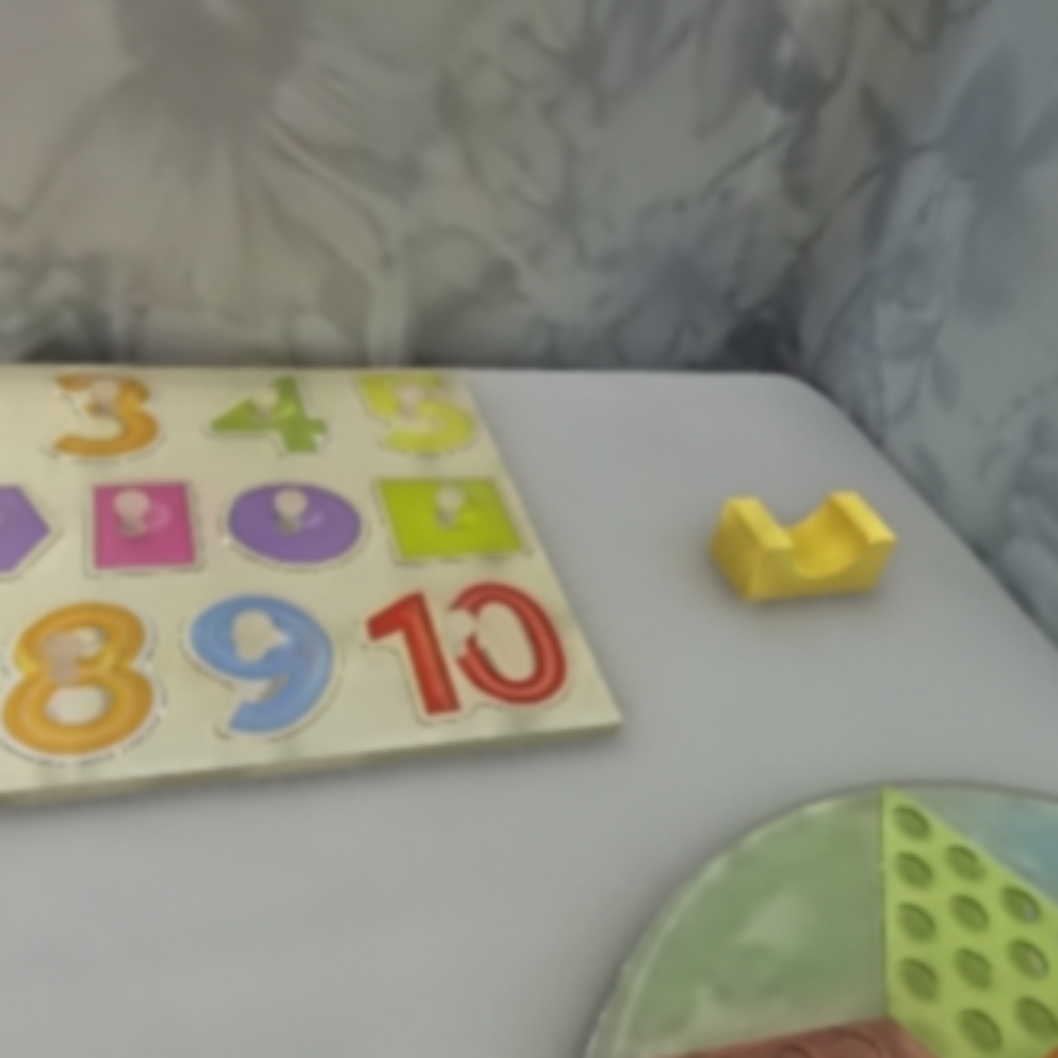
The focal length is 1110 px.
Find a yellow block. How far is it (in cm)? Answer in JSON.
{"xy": [807, 560], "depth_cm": 43.6}
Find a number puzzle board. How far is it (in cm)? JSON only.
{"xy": [113, 506], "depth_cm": 36.4}
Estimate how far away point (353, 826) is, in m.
0.31
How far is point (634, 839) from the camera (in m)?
0.32
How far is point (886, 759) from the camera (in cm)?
37.1
